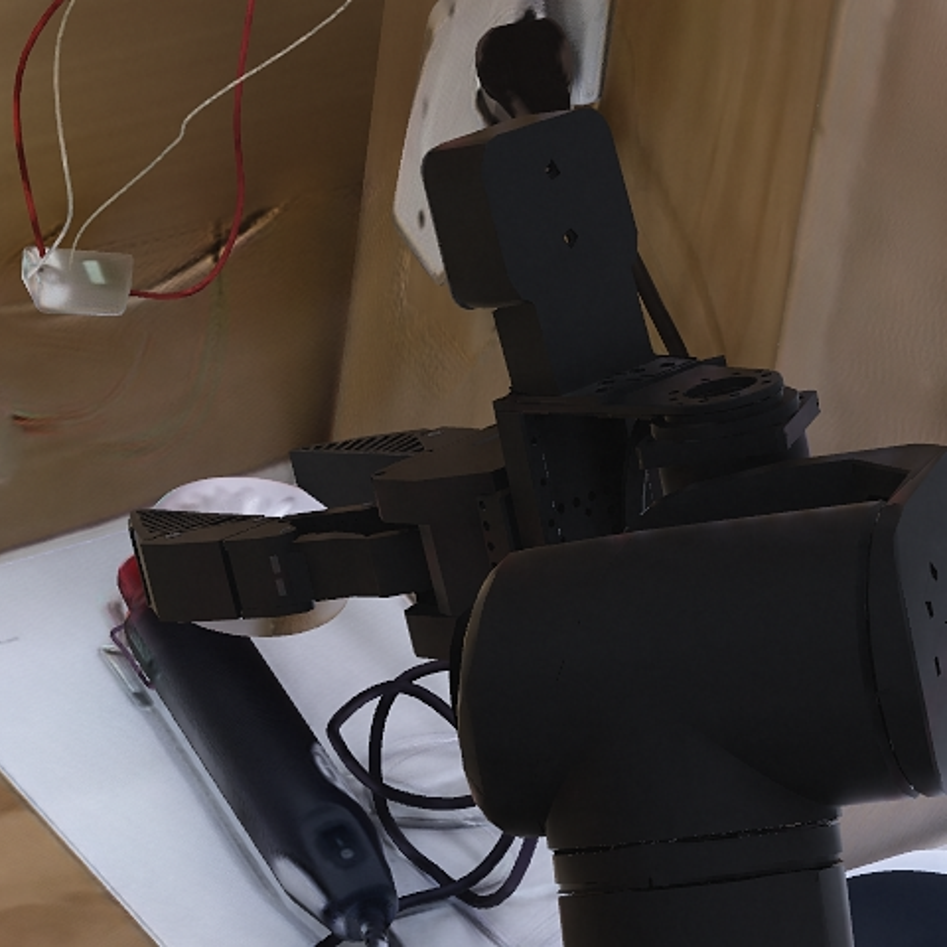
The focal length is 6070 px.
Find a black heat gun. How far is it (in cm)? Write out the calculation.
Location: (277, 752)
Endpoints: (213, 780), (303, 718)
Size in pixels = sqrt((303 - 213)**2 + (780 - 718)**2) = 109 px
Actual size ~ 4.0 cm
Distance from the camera = focal length * actual size / size in pixels = 6070 * 4.0 / 109 = 222.8 cm
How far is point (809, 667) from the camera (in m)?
1.527
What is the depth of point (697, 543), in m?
1.557
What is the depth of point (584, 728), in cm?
155.1
